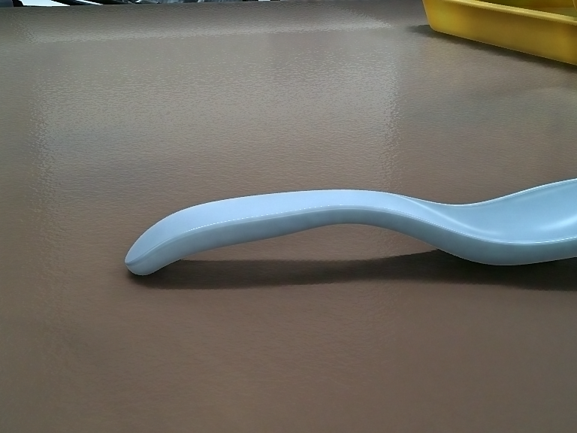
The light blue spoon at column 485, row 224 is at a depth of 209 mm.
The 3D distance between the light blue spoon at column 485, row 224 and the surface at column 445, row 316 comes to 45 mm.
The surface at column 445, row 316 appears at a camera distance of 175 mm.
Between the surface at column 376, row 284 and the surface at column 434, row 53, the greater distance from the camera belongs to the surface at column 434, row 53.
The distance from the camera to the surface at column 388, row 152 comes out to 293 mm.
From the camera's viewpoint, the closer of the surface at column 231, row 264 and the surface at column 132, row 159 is the surface at column 231, row 264.
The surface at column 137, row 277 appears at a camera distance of 190 mm.
